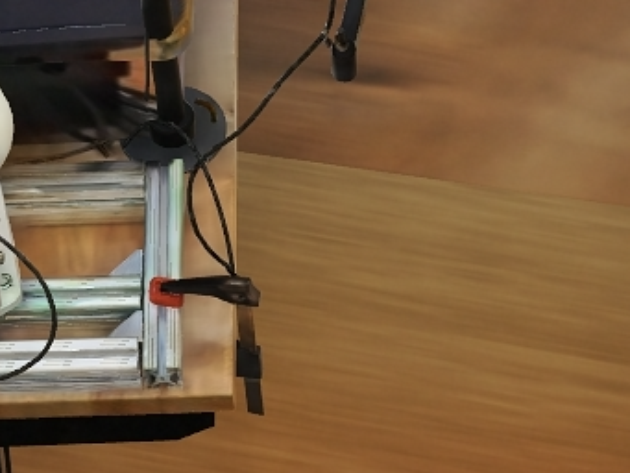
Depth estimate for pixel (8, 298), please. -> Maybe 4.68 m.
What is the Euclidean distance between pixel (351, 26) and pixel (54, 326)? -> My estimate is 0.47 m.
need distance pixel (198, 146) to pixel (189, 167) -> approx 0.03 m
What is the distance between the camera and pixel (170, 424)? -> Depth: 4.73 m.
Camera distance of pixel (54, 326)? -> 4.11 m or so.
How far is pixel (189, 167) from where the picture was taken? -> 4.82 m.
